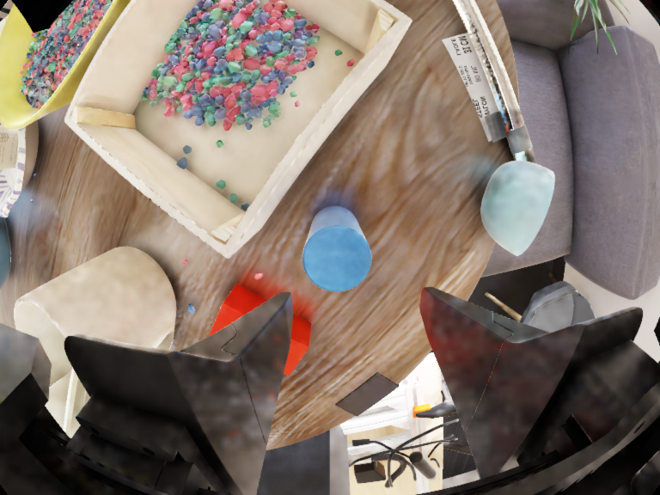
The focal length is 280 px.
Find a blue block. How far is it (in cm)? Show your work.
Position in the image: (330, 251)
Endpoints: (303, 248), (370, 248)
Apparent size = 370 − 303 = 67 px
Physical size ≈ 2.8 cm
Depth = focal length × physical size ÷ apparent size = 280 × 2.8 ÷ 67 = 11.7 cm
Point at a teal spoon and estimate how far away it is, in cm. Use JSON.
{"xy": [517, 187], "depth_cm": 12.2}
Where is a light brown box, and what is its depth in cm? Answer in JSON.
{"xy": [203, 98], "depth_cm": 14.1}
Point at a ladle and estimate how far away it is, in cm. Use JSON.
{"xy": [475, 75], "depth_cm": 14.4}
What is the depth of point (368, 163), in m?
0.164
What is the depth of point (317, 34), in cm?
13.5
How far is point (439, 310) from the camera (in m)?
0.088
